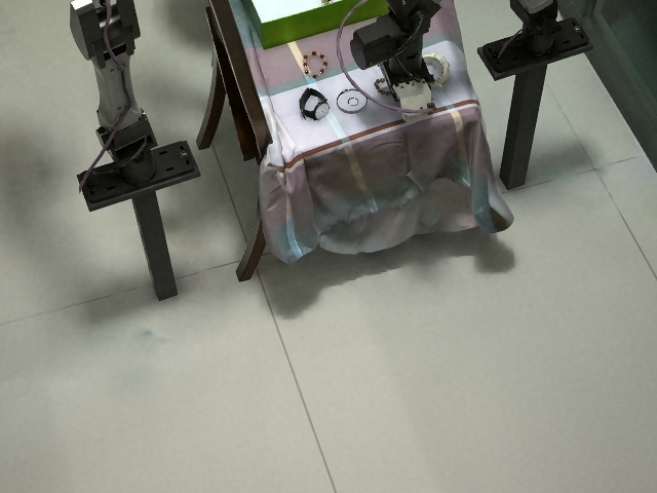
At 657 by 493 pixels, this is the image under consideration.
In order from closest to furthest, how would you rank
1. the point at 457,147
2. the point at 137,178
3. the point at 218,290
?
the point at 137,178
the point at 457,147
the point at 218,290

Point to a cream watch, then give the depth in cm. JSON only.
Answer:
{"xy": [434, 59], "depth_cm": 239.4}

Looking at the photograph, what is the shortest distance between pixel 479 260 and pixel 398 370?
0.322 m

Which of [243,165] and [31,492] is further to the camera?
[243,165]

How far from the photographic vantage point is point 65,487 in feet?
7.838

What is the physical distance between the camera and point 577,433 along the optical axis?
2472 millimetres

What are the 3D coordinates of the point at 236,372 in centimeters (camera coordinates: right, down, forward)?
(-18.4, 25.2, 253.2)

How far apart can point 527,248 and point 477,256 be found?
0.360 ft

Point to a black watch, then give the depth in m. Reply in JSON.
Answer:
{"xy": [316, 114], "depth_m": 2.341}

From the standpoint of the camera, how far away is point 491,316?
261.6 centimetres

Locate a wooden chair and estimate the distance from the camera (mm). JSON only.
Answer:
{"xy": [242, 96], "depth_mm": 2153}

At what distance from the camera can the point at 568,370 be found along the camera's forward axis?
8.368ft

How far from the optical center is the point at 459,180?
2.495m

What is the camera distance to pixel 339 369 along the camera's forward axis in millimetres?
2541

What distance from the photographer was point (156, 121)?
2884 mm

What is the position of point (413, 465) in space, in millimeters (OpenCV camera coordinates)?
(162, 420, 2428)

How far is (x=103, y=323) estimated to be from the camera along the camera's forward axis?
2.589 meters

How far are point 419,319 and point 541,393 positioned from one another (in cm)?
29.0

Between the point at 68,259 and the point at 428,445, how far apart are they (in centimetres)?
85.4

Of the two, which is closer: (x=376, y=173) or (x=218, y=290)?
(x=376, y=173)
